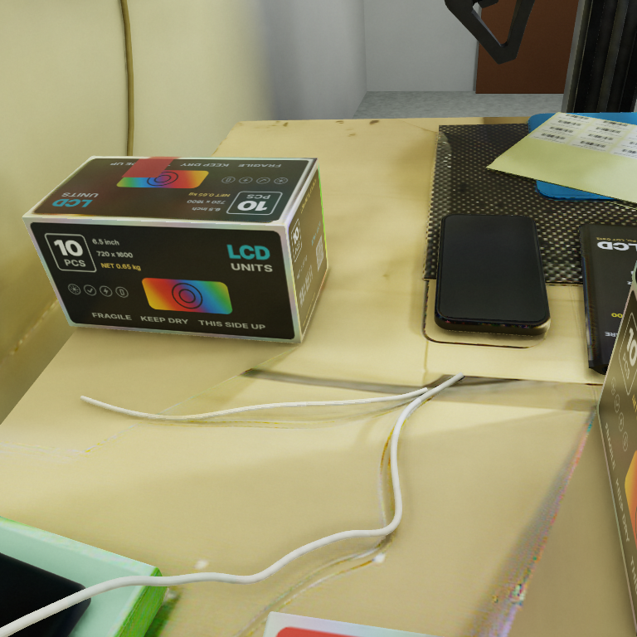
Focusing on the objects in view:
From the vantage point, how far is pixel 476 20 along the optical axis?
0.439m

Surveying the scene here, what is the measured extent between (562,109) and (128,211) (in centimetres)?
92.2

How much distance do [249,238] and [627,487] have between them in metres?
0.244

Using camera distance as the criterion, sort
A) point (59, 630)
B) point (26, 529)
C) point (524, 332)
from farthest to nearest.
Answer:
point (524, 332) → point (26, 529) → point (59, 630)

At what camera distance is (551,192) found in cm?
55.1

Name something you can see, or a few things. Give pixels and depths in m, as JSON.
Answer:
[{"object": "white cable", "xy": [418, 392], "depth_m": 0.375}, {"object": "blue mat", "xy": [559, 192], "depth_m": 0.551}, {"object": "product box", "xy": [99, 249], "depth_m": 0.408}, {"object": "barcode label sheet", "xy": [603, 162], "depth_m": 0.586}, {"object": "black phone", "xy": [503, 258], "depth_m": 0.464}]

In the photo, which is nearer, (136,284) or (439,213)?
(136,284)

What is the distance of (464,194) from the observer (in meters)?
0.568

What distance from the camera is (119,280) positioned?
16.64 inches

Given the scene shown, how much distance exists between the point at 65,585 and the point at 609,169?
1.815 feet

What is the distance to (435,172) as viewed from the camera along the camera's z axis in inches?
23.96

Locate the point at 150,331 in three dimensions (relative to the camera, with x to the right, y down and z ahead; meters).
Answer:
(-0.123, 0.009, 0.448)

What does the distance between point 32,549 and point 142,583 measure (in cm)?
8.5

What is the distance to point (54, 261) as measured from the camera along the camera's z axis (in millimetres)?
424

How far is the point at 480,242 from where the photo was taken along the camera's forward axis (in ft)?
1.588

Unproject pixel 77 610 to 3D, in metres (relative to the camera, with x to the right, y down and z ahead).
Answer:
(-0.101, 0.123, 0.258)

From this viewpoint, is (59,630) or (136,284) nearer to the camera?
(59,630)

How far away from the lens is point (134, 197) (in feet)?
1.352
